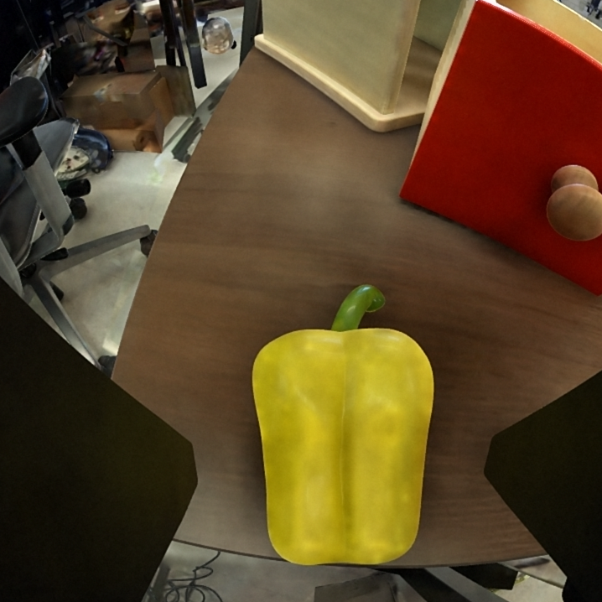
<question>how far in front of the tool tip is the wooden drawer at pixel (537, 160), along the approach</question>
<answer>The wooden drawer at pixel (537, 160) is 1.3 inches ahead.</answer>
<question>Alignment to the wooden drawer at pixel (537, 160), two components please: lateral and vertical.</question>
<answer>Correction is 2.8 inches to the right and 3.4 inches up.</answer>
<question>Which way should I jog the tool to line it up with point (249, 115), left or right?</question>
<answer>Confirmed: left.</answer>
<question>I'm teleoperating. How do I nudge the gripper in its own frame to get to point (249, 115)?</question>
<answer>In the end effector's own frame, reaching point (249, 115) takes a move of 1.6 inches to the left, 5.1 inches up and 4.8 inches forward.</answer>
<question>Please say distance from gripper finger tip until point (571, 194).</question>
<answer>Something like 4.1 inches.</answer>
